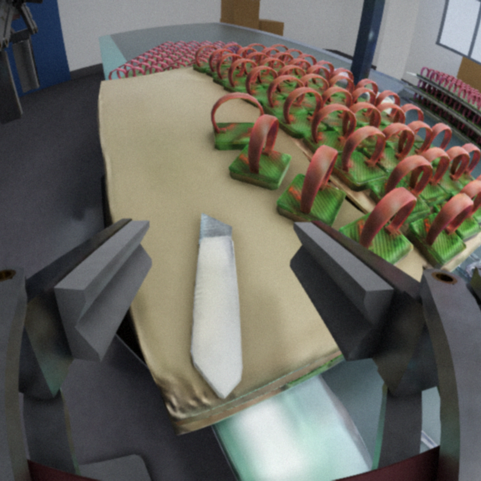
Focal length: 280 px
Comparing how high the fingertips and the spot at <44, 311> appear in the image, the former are higher.
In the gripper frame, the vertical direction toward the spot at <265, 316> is down.
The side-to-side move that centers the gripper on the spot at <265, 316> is 0.9 inches right.
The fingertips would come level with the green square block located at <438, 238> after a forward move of 1.9 inches.
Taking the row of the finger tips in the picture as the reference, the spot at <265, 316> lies below it.
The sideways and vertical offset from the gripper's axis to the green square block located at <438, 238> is 6.6 inches right and 0.6 inches down.
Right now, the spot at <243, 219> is 3.0 inches from the gripper tips.
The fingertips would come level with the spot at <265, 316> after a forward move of 0.5 inches.
